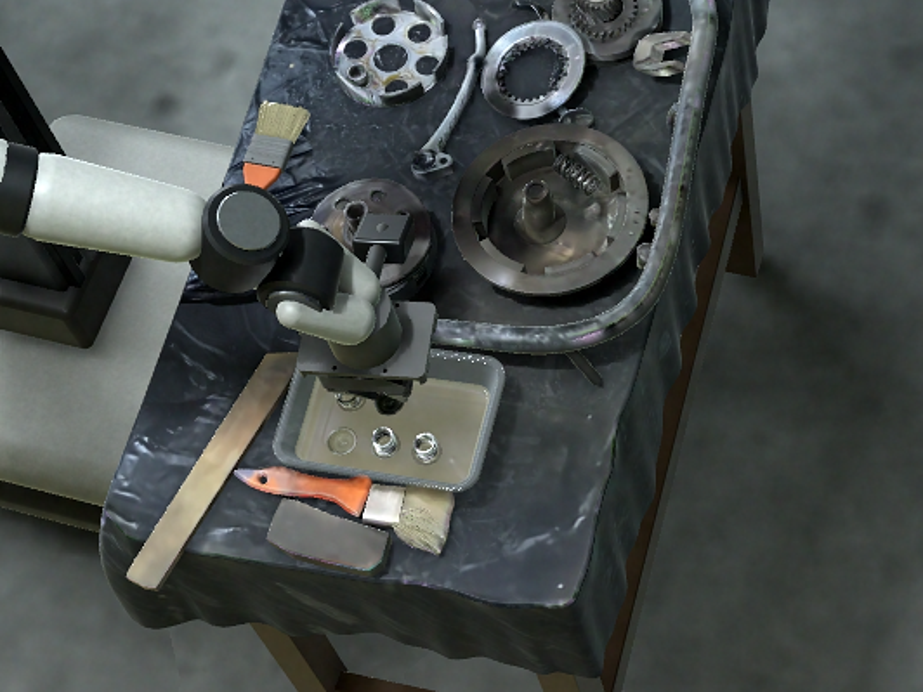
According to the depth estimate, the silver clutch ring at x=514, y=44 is 1.94 m from the camera.
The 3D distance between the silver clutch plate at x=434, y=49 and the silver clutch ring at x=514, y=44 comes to 0.08 m.
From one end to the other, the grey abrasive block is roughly 0.10 m.
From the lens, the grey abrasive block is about 1.73 m away.
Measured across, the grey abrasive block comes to 0.04 m.
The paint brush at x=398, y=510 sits 1.75 m from the camera.
